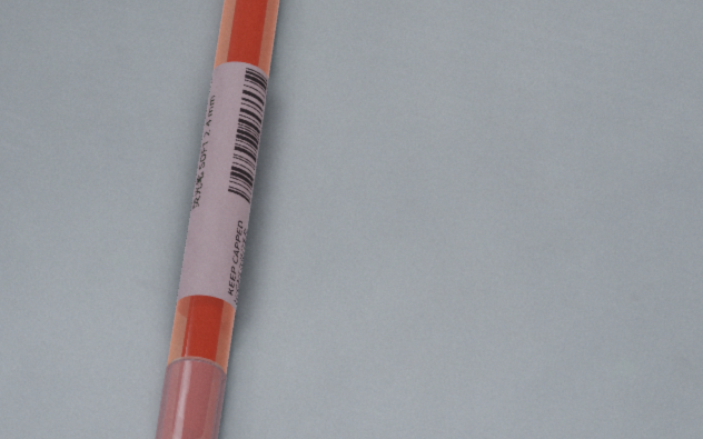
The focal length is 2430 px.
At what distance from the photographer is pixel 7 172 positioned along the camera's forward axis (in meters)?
0.438

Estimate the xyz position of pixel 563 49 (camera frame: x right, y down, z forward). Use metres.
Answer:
(0.037, -0.030, 0.428)

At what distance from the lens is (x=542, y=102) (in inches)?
16.66

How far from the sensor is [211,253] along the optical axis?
1.339ft

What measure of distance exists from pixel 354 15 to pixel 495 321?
0.070m

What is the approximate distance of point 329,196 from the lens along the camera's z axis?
0.422 m

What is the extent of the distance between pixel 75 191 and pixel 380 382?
71mm

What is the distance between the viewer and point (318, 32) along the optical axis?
0.441 meters

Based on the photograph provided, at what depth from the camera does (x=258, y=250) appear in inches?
16.50

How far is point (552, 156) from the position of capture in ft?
1.368

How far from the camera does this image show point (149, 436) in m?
0.404

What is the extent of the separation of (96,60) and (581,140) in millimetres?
93

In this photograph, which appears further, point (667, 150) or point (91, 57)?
point (91, 57)

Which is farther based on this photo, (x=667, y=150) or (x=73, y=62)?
(x=73, y=62)

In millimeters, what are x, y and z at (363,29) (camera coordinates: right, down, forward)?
(2, -34, 439)

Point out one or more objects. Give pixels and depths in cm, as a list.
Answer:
- orange pen (250, 22): 43.2 cm

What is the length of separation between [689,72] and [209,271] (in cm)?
9.0
